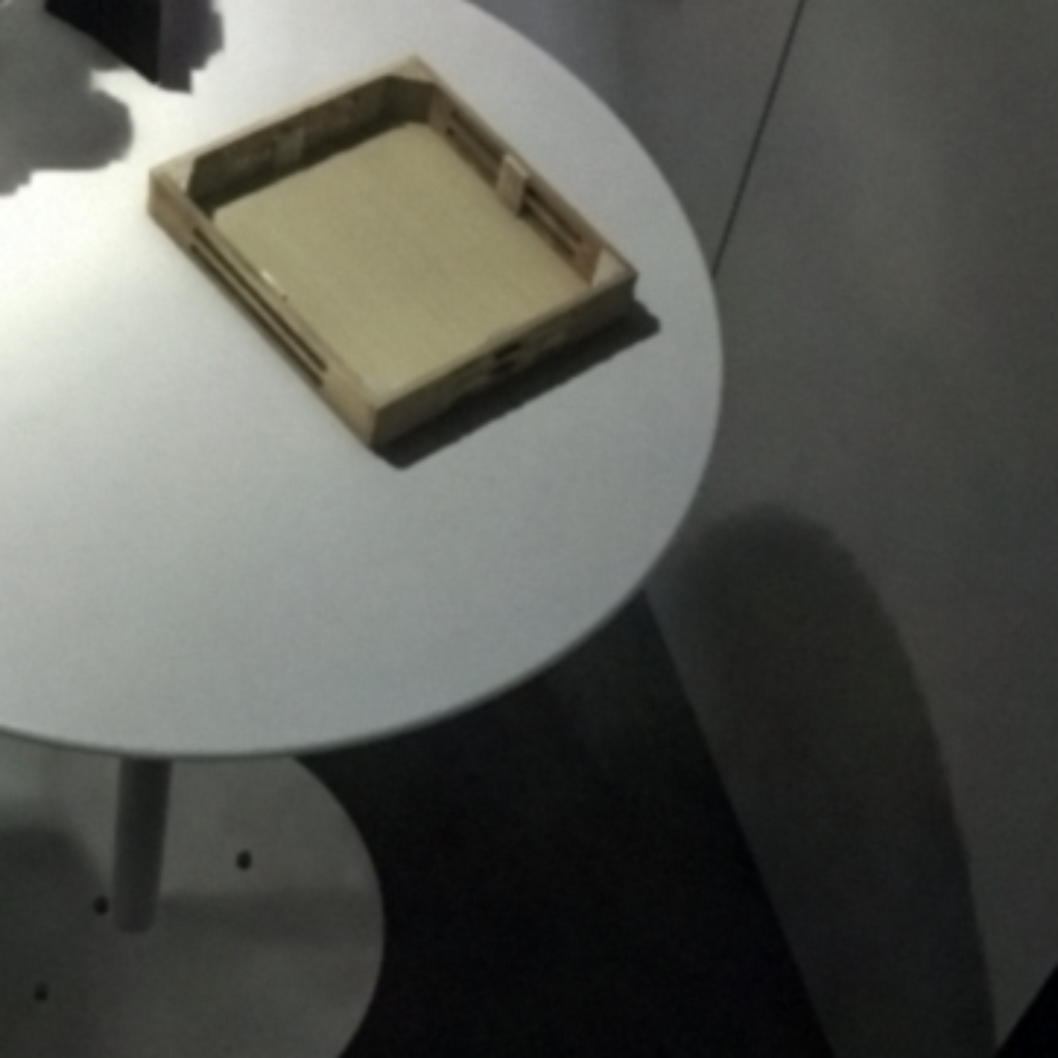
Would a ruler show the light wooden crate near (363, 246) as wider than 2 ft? No.
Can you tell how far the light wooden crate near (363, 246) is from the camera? Roughly 7.3 ft.
